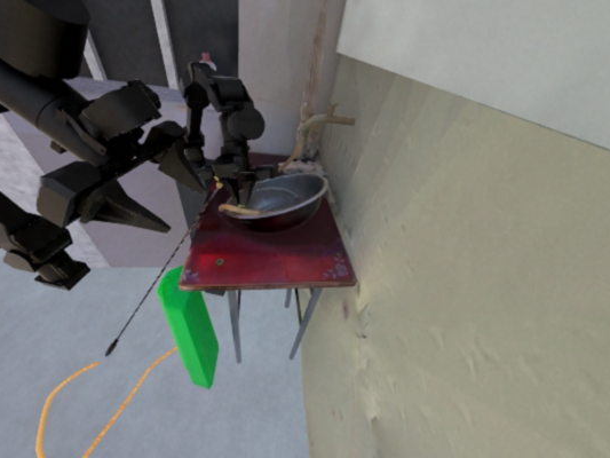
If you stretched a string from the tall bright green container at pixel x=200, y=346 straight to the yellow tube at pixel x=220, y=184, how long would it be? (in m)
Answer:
0.731 m.
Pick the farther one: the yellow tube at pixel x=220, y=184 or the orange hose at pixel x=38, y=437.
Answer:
The orange hose.
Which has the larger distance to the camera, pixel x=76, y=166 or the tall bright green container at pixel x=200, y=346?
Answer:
The tall bright green container at pixel x=200, y=346.
